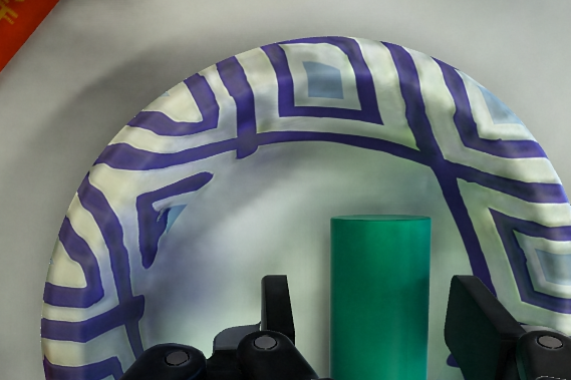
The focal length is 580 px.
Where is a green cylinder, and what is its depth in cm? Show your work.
Location: (381, 292)
Opposite edges: (329, 319), (428, 320)
Size in pixels = sqrt((428 - 329)^2 + (320 - 319)^2) = 99 px
Actual size ≈ 2.9 cm
Distance from the camera = focal length * actual size / size in pixels = 580 * 2.9 / 99 = 17.0 cm
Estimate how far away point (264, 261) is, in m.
0.184
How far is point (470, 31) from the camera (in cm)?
18.9
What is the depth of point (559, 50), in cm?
19.6
